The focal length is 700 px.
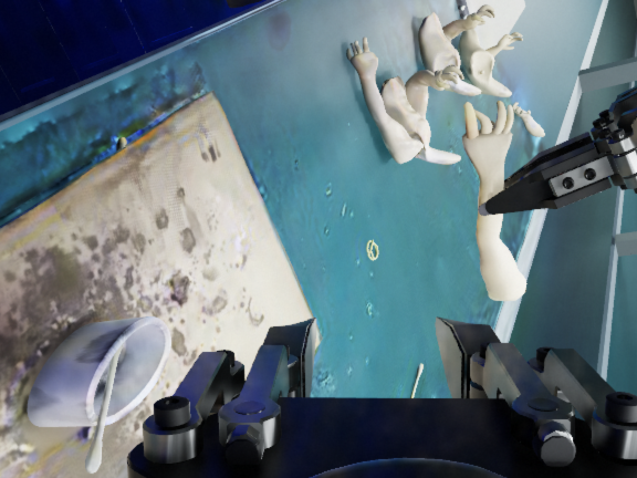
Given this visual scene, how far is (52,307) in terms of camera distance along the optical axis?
0.259 m

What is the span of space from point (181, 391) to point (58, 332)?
0.145 meters

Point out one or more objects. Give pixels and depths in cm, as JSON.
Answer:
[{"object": "cream figure torso", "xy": [435, 41], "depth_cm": 63.1}, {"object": "white cotton swab", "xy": [94, 450], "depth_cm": 21.5}]

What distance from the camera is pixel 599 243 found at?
4.864ft

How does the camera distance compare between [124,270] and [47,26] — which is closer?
[124,270]

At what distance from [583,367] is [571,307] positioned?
1059mm

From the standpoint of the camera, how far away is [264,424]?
0.392 ft

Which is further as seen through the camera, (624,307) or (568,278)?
(624,307)

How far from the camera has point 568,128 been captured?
128.9 cm

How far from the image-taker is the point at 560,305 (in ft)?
3.477

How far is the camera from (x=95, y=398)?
0.849ft

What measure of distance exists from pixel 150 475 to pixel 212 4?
473 mm

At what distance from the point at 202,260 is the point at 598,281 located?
1243 millimetres

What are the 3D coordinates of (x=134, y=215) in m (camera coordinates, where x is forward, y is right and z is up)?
(0.301, -0.078, 0.010)

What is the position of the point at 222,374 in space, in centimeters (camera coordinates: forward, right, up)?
(14.9, -2.0, -2.9)

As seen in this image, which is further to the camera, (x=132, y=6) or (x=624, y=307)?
(x=624, y=307)

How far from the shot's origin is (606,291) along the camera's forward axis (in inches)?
57.63

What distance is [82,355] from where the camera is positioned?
0.246 meters
